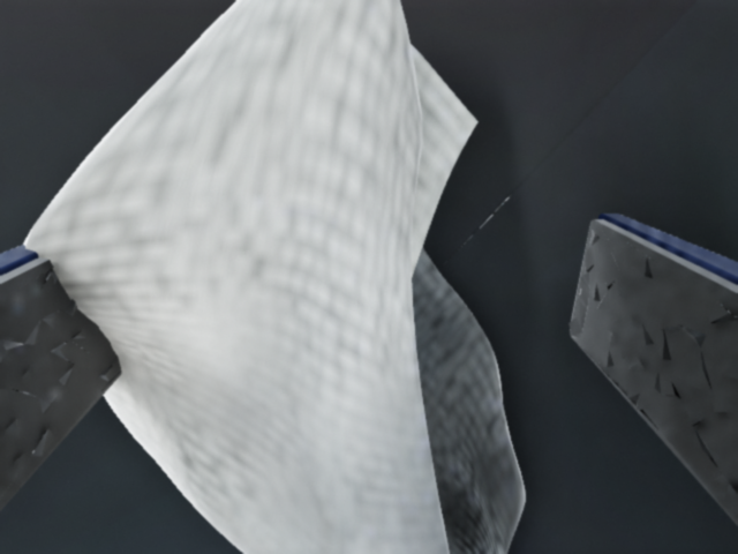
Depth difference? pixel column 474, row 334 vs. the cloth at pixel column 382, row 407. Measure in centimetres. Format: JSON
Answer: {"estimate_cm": 6.2}
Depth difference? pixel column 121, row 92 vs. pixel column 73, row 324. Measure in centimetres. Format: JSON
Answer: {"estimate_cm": 7.7}
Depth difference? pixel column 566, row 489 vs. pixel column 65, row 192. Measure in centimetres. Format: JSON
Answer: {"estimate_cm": 5.6}
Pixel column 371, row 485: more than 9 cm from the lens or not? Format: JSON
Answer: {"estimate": false}
